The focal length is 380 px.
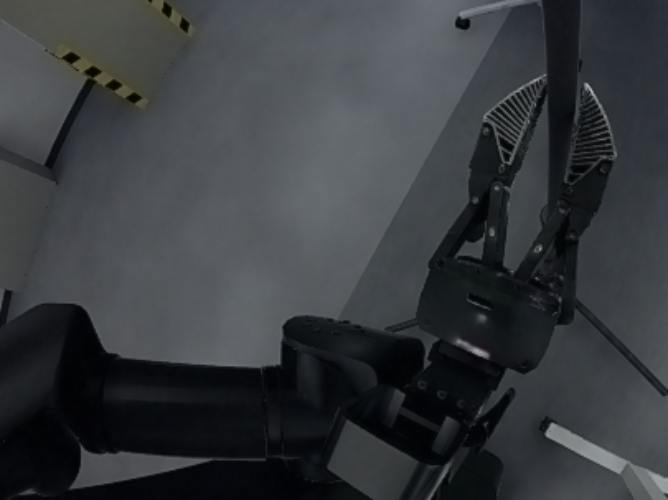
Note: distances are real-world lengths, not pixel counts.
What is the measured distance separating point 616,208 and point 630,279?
0.231m

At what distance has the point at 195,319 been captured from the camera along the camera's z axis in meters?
1.682

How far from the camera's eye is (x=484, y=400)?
0.186 m

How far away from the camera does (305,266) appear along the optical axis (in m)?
1.445

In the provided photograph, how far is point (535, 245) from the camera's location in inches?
7.58

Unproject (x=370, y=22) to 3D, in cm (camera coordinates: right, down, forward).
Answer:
(13.5, -107.0, 158.3)

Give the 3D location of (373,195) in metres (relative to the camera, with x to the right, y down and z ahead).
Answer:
(0.142, -0.196, 1.370)

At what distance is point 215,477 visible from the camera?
27.31 inches

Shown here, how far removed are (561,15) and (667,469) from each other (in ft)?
4.317

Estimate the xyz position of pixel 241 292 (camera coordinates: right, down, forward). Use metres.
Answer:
(-0.389, 0.179, 1.574)

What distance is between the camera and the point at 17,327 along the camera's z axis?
205 millimetres

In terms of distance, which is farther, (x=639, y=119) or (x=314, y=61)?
(x=314, y=61)

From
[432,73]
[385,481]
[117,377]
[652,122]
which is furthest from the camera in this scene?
[432,73]

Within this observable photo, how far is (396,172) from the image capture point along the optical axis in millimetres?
1345

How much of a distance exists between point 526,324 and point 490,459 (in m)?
0.884

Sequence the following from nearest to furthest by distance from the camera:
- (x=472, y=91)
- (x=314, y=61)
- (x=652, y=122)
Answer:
1. (x=652, y=122)
2. (x=472, y=91)
3. (x=314, y=61)

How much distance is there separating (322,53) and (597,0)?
128.6 cm

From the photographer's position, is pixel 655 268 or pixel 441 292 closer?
pixel 441 292

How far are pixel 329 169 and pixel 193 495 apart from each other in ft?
3.968

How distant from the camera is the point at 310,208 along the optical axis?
4.887 ft

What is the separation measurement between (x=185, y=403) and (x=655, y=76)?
5.230ft

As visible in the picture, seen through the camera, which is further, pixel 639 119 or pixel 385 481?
pixel 639 119

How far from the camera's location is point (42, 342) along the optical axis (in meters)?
0.202
